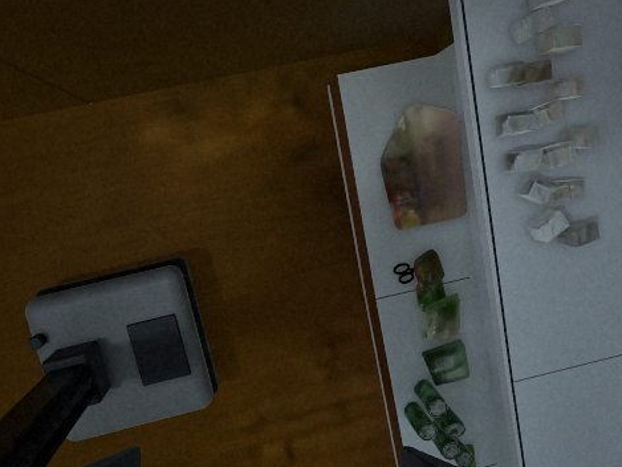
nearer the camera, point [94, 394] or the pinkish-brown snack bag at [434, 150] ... Point [94, 394].
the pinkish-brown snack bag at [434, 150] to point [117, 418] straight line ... 1277 mm.
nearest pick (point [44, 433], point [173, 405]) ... Point [44, 433].
